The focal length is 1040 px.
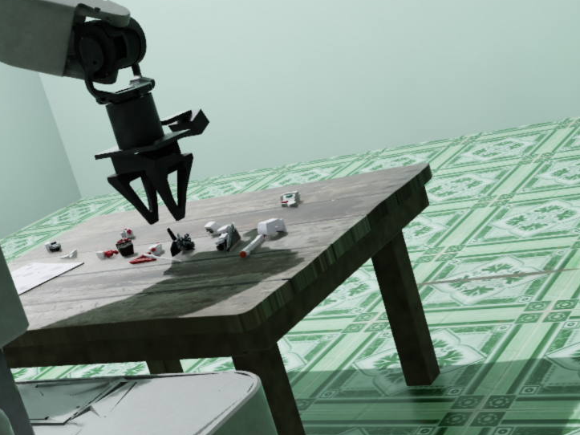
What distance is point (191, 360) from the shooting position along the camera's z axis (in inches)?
70.45

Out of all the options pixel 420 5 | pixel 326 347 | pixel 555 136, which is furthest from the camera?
pixel 420 5

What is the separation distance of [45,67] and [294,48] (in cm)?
194.8

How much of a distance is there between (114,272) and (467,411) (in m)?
0.48

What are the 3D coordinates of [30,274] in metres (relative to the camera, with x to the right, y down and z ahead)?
(-0.353, 0.078, 1.420)

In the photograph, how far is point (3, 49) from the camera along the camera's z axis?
1197mm

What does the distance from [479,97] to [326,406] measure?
160.5 cm

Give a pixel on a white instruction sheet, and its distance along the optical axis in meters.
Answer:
(28,273), 1.433 meters

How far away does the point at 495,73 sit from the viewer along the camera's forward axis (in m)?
2.82

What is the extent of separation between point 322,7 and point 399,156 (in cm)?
49.4

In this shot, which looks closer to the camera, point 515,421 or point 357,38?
point 515,421

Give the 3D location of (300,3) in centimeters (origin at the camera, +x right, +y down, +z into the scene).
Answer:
(3.0, -62.3, 304.4)

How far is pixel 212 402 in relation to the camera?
0.93 meters

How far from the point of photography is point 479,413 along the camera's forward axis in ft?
4.27

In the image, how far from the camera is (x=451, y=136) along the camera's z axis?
2.95 m

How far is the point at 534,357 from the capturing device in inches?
55.56

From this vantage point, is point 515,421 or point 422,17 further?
point 422,17

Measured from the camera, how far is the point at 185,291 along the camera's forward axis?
3.715 ft
